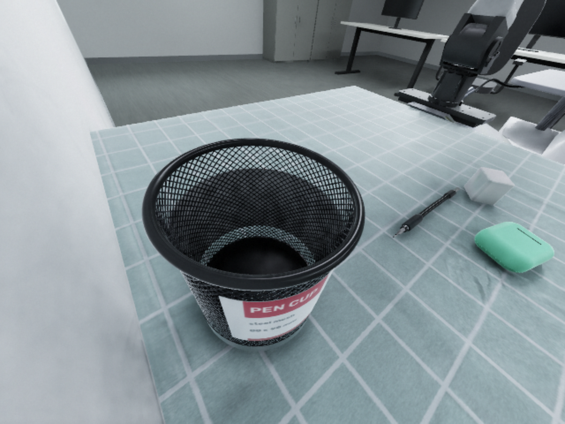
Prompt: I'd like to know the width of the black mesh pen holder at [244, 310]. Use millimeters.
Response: 84

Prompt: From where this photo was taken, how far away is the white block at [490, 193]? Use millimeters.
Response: 249

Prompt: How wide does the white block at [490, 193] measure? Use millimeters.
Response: 46

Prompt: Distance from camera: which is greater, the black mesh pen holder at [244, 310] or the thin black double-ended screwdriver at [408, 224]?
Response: thin black double-ended screwdriver

